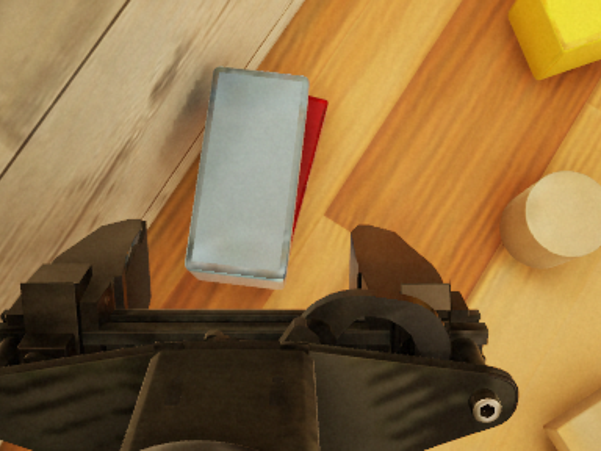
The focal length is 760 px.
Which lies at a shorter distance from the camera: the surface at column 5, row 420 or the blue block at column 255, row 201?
The surface at column 5, row 420

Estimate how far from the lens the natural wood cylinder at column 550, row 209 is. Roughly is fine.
Around 0.24 m

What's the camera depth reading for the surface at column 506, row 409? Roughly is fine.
Around 0.14 m

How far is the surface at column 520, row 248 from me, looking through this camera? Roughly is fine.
Around 0.26 m

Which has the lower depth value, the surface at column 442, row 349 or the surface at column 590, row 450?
The surface at column 442, row 349

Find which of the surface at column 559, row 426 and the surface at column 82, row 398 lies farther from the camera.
The surface at column 559, row 426

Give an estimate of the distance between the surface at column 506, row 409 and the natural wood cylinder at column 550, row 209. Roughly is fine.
Around 0.12 m

